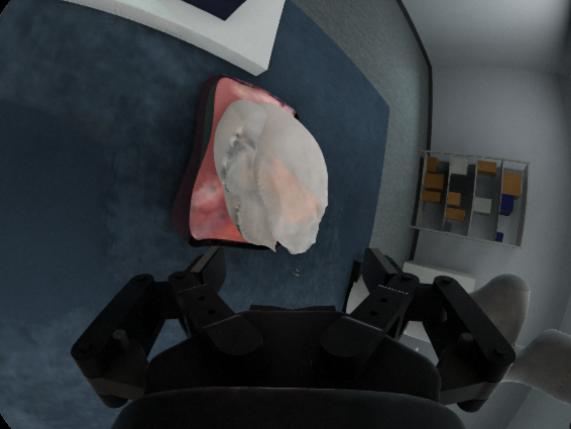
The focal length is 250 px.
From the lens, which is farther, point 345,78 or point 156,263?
point 345,78

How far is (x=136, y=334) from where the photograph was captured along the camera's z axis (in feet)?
0.243

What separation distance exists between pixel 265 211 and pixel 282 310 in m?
0.130

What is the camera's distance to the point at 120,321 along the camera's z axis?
0.216ft

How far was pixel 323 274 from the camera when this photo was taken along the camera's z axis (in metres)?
0.437

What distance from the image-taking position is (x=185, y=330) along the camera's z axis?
3.64 inches

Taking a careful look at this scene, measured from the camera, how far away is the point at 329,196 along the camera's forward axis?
41.1 centimetres

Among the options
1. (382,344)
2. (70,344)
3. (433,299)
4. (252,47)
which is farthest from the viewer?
(252,47)

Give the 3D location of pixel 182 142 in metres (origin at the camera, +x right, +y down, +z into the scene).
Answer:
(-0.101, -0.070, 0.218)

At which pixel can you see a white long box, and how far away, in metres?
(199, 29), 0.178 metres

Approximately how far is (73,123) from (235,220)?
168mm

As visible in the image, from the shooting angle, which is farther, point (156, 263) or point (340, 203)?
point (340, 203)

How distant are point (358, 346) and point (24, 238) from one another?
24.3 centimetres

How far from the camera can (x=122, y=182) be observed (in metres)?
0.183

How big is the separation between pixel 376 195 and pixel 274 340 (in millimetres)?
546

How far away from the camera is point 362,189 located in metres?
0.498

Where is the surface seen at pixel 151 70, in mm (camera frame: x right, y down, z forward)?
(-126, -134, 178)

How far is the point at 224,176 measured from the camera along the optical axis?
19.0 cm
